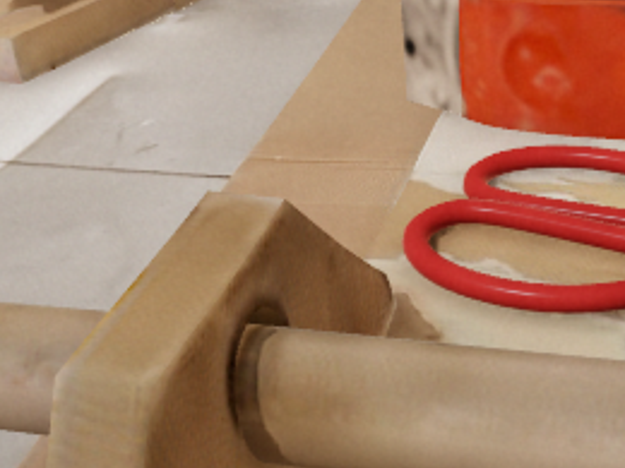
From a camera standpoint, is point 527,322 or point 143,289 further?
point 527,322

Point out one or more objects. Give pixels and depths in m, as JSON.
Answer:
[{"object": "red handled scissors", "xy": [501, 212], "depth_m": 0.377}]

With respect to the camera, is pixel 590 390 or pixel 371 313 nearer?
pixel 590 390

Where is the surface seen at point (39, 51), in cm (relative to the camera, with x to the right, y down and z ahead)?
(-15.5, -10.4, 64.3)

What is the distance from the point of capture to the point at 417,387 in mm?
215

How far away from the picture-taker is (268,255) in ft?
0.803

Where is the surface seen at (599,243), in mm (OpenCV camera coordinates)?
(96, 3, 358)

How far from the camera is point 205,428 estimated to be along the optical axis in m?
0.213

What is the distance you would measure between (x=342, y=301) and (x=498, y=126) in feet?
0.635

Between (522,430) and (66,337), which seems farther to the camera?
(66,337)

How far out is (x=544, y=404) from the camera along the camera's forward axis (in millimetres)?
207

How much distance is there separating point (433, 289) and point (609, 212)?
0.231 feet

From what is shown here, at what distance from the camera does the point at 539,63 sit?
439mm

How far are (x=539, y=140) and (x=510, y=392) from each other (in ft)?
0.833

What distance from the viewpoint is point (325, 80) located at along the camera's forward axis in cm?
58.7

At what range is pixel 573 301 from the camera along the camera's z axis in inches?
12.68

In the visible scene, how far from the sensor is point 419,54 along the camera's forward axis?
1.575ft

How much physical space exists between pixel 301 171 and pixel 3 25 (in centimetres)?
30.7
